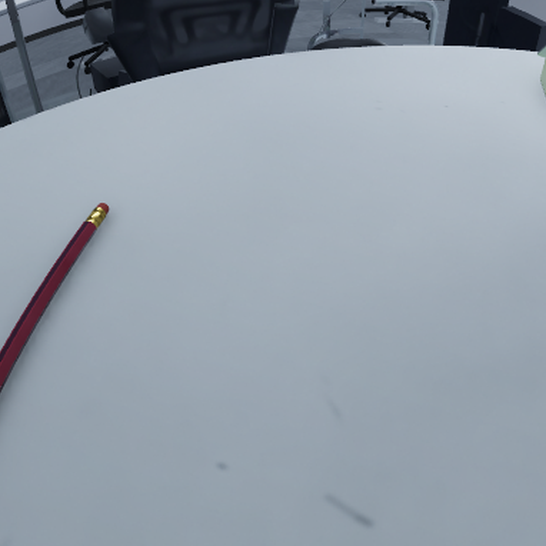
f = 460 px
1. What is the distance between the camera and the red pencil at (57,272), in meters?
0.20 m.
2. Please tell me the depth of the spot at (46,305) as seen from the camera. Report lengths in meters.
0.19 m.
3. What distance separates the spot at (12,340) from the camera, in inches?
7 in.
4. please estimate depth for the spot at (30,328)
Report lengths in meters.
0.18 m.
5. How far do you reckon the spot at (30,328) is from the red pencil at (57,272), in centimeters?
3 cm.
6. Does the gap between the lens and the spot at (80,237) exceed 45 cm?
No.
